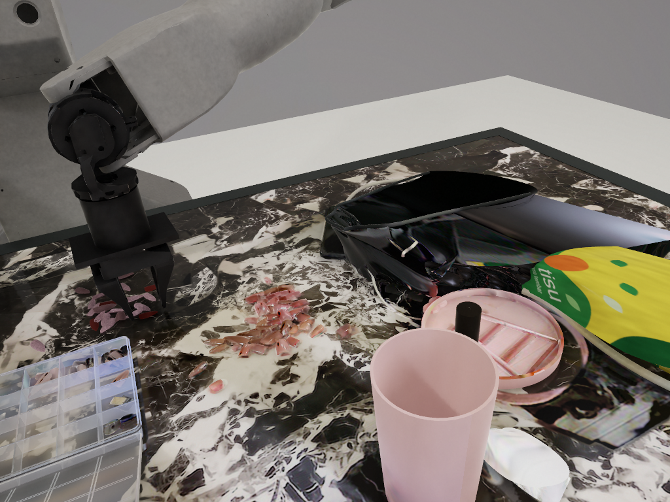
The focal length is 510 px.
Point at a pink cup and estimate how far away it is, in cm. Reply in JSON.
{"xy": [414, 407], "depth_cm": 38.8}
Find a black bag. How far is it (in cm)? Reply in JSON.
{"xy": [450, 225], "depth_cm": 57.4}
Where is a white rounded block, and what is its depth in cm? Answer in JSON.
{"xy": [513, 450], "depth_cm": 38.8}
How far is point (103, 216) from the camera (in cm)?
49.3
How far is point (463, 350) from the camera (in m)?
0.35
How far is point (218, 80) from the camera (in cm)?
52.1
